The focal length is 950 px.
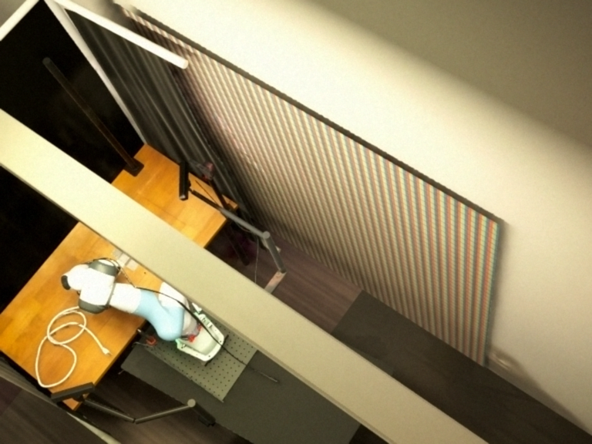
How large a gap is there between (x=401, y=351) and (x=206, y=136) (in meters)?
1.511

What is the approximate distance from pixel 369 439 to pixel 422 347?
54.2 centimetres

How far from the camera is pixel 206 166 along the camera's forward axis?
409.2 centimetres

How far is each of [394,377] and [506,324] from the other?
1029 mm

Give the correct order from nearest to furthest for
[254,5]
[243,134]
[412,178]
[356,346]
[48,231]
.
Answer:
[254,5]
[412,178]
[243,134]
[48,231]
[356,346]

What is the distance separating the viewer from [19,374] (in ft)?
14.680

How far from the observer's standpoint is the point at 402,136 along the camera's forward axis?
3005mm

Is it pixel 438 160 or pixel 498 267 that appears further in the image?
pixel 498 267

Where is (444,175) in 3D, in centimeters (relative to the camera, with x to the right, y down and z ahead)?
(47.5, -14.9, 305.2)

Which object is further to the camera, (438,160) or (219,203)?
(219,203)

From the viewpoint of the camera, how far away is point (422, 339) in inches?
193.00

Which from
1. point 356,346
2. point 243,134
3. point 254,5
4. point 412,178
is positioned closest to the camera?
point 254,5

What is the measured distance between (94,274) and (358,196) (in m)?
1.076

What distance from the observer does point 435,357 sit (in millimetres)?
4857

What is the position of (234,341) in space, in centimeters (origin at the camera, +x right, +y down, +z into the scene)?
(-27.2, 53.2, 423.0)

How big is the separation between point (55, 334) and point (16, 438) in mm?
950

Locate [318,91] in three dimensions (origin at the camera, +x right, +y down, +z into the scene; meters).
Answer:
(0.075, -0.430, 3.134)

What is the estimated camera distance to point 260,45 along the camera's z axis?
312.2cm

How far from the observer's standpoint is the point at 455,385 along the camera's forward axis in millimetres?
4788

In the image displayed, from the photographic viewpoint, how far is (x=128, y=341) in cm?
434.3

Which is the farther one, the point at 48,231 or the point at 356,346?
the point at 356,346

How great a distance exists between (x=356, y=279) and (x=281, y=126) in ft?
5.051

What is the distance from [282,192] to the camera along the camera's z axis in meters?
4.374
